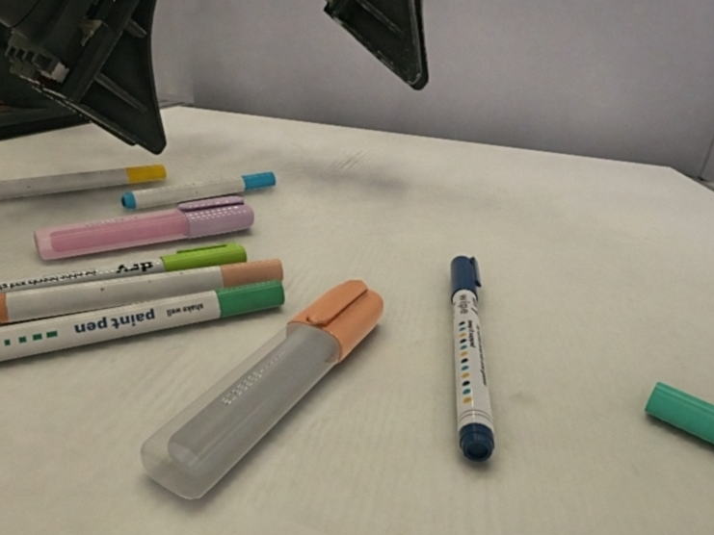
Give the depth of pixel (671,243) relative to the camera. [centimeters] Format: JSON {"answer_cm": 39.0}
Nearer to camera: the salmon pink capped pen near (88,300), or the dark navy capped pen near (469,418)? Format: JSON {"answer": "dark navy capped pen"}
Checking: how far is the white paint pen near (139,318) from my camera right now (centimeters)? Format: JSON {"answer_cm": 19.7}
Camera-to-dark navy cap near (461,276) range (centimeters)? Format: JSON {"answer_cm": 26.1}
